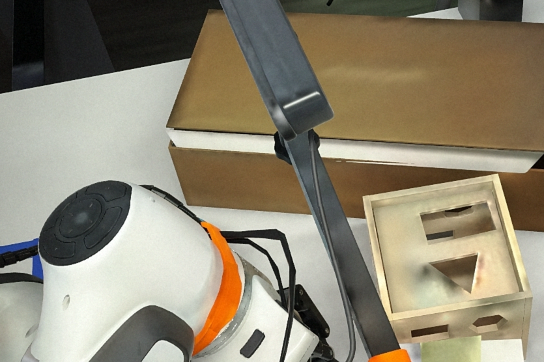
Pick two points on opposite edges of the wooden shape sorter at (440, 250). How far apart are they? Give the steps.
Actual span ~ 12.0 cm
Opposite edges: (383, 260), (505, 240)
Apparent span = sqrt((505 - 383)**2 + (260 - 240)**2) = 124 px
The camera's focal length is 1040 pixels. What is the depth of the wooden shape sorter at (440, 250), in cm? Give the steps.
Distance from the camera = focal length * actual span / apparent span = 1040 * 12.0 / 124 = 100.6 cm
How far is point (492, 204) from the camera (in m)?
1.032
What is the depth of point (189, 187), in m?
1.187
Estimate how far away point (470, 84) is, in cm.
111.5
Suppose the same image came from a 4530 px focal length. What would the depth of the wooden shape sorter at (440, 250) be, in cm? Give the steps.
Distance from the camera = focal length * actual span / apparent span = 4530 * 12.0 / 124 = 438.4 cm
